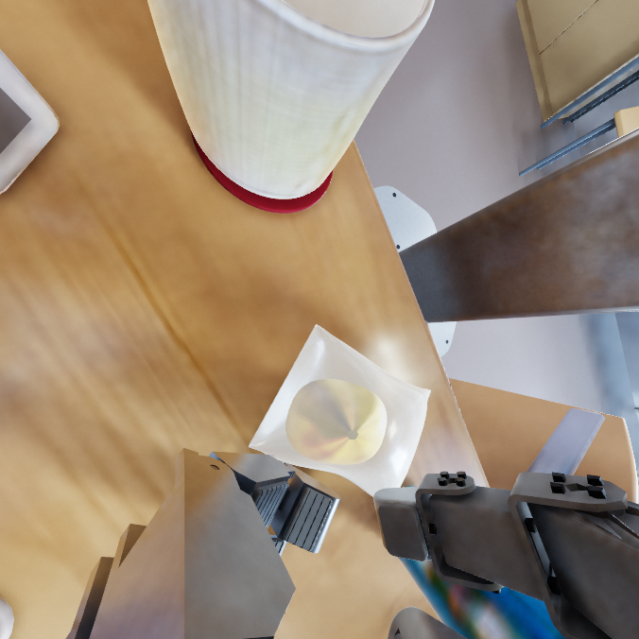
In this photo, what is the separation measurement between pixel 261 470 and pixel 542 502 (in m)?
0.10

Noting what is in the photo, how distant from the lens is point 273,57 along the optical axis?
2.48 inches

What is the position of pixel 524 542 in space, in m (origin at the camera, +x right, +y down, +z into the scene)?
(0.068, 0.073, 0.061)

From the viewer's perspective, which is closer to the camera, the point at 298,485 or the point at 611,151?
the point at 298,485

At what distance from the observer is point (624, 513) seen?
50mm

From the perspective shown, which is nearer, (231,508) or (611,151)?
(231,508)

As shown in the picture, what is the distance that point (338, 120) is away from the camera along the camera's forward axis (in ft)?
0.28

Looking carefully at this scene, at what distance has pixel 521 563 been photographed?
0.200 ft

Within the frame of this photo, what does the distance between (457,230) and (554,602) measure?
311 mm

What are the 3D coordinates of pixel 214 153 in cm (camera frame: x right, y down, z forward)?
(-4.7, -7.6, 11.0)

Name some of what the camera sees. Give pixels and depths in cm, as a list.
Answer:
- translucent square packet (374, 414): 10.6 cm

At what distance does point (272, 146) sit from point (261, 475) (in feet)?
0.41

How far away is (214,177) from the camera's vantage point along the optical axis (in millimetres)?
129

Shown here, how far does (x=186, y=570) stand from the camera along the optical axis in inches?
1.23

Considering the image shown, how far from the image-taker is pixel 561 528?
56mm

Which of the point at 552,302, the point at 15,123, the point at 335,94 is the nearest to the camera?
the point at 335,94

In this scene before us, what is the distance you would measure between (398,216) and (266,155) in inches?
23.76

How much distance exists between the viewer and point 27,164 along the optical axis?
106mm
